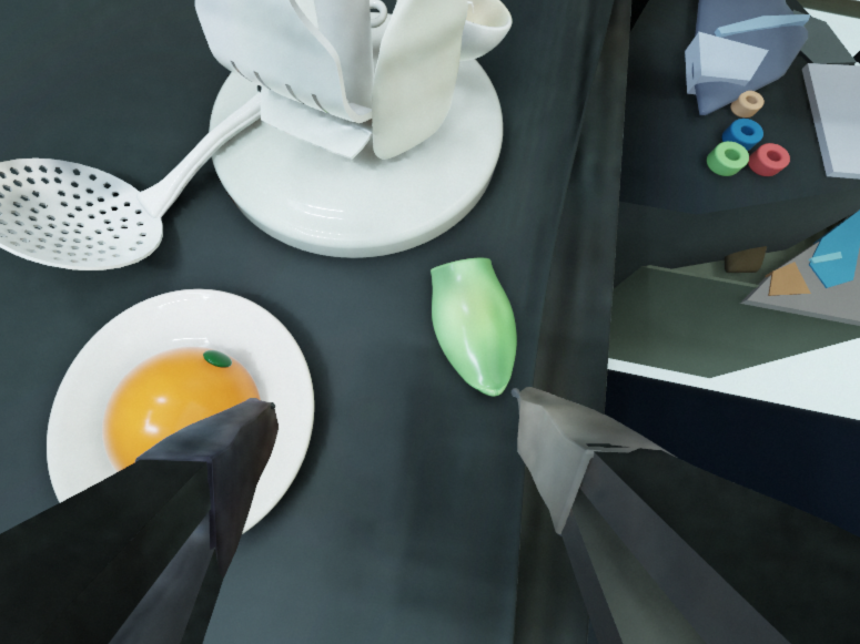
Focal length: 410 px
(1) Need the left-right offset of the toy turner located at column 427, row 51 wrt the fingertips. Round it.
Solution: right 1 centimetre
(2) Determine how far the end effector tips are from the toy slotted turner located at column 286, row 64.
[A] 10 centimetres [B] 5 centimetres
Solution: [A] 10 centimetres
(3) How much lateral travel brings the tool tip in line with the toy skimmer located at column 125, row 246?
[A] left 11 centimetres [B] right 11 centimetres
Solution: [A] left 11 centimetres
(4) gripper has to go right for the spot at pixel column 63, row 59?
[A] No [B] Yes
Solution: [A] No
